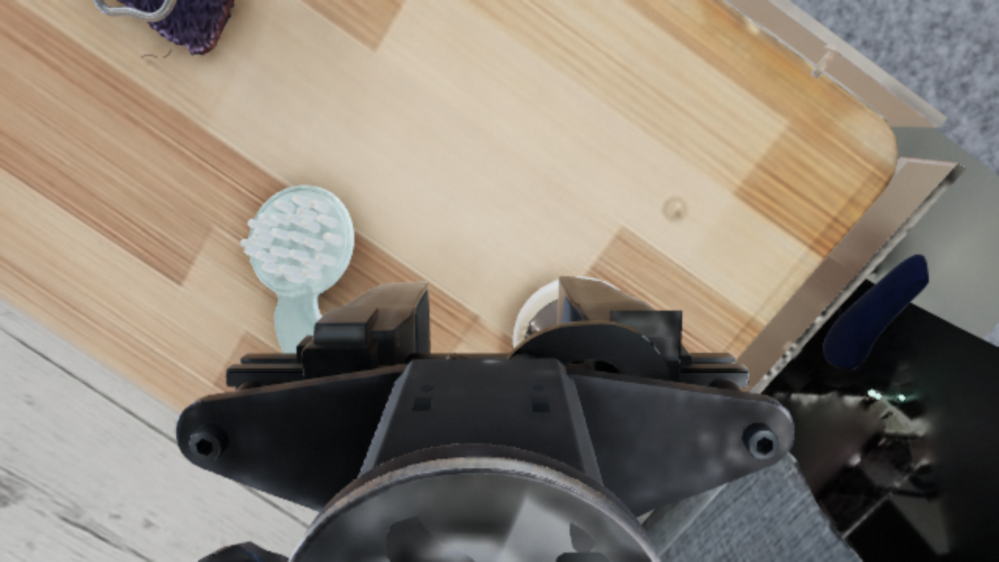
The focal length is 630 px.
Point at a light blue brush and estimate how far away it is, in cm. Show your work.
Pixel: (312, 234)
Endpoints: (262, 281), (353, 246)
Size in pixels = √((353 - 262)² + (281 - 246)²) = 97 px
Physical size ≈ 3.8 cm
Depth = focal length × physical size / size in pixels = 630 × 3.8 / 97 = 24.7 cm
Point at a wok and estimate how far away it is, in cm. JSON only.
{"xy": [139, 14], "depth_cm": 19.3}
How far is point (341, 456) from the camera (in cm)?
10.5
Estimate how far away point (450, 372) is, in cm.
9.8
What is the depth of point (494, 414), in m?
0.084
